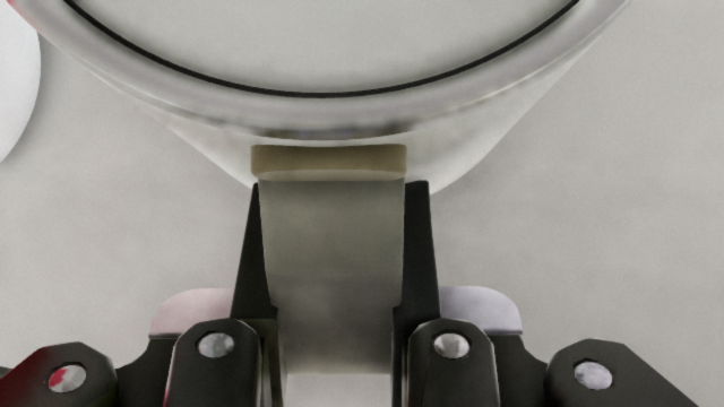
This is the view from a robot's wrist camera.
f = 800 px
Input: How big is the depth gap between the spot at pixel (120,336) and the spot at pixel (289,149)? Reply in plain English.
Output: Estimated 9.9 cm.
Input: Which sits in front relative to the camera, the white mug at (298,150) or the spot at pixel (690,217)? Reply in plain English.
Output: The closer one is the white mug at (298,150).
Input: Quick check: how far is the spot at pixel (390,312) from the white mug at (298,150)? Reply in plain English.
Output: Close to 3.7 cm.
